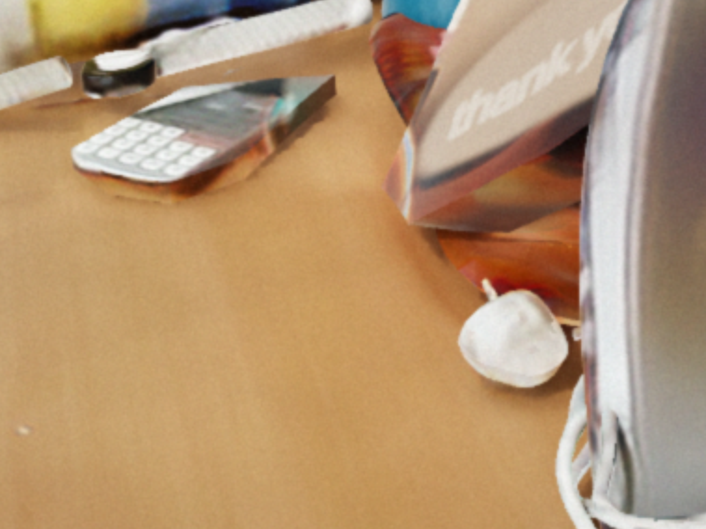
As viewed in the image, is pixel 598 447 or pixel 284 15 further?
pixel 284 15

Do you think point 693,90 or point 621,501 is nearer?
point 693,90

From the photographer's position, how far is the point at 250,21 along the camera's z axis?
1058 millimetres

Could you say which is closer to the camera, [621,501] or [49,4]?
[621,501]

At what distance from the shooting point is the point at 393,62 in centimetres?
97.5

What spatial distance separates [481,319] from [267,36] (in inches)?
14.27

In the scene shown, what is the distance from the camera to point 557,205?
0.782m

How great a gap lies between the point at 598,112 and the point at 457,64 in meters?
0.267

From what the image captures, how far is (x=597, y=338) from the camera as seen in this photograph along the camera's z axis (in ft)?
2.082

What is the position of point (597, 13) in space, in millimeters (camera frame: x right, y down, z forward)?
(97, -99, 744)

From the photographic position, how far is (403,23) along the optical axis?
1.021 metres

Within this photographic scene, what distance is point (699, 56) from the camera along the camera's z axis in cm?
59.9

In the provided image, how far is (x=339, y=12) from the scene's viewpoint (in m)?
1.074

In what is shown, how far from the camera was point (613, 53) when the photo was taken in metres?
0.609

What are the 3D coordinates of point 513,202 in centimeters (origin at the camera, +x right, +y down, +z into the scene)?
(6.7, -2.6, 77.9)

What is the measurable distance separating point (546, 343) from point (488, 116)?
0.117 meters
